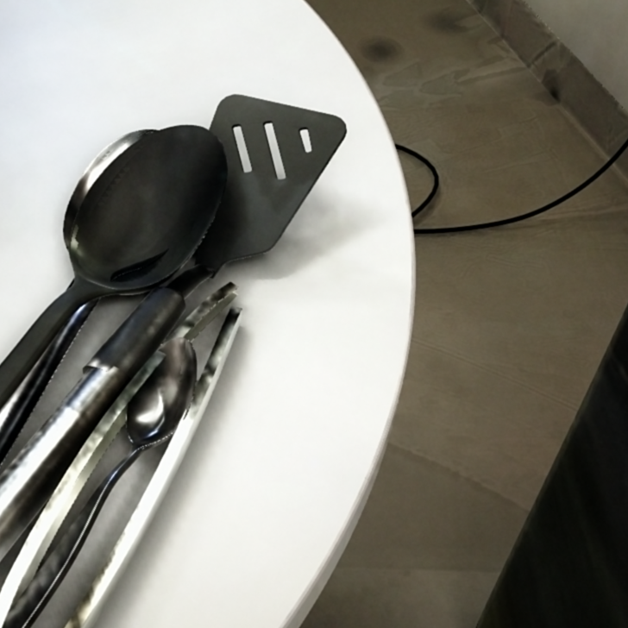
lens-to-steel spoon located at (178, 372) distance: 55.9 centimeters
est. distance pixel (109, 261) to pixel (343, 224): 13.7 centimeters
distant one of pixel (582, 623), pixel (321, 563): Pixel (582, 623)
